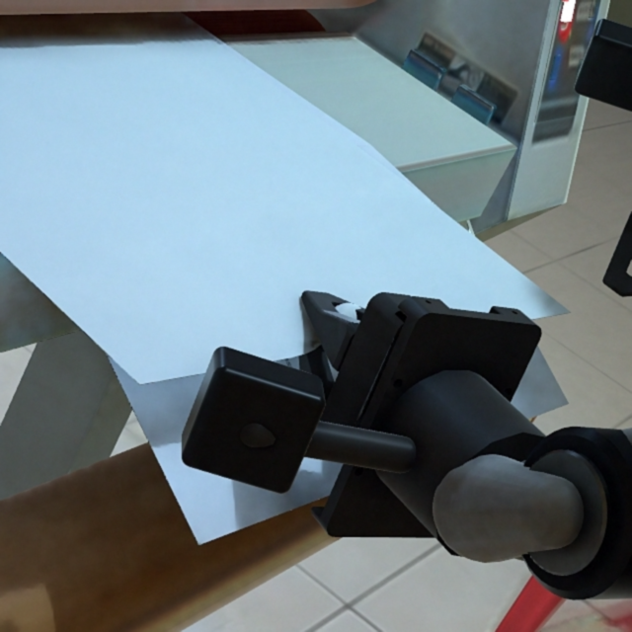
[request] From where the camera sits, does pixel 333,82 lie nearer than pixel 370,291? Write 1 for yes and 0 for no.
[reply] 0
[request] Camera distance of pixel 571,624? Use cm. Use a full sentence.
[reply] The camera sees pixel 571,624 at a depth of 232.8 cm.
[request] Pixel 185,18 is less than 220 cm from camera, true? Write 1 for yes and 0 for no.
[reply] 1
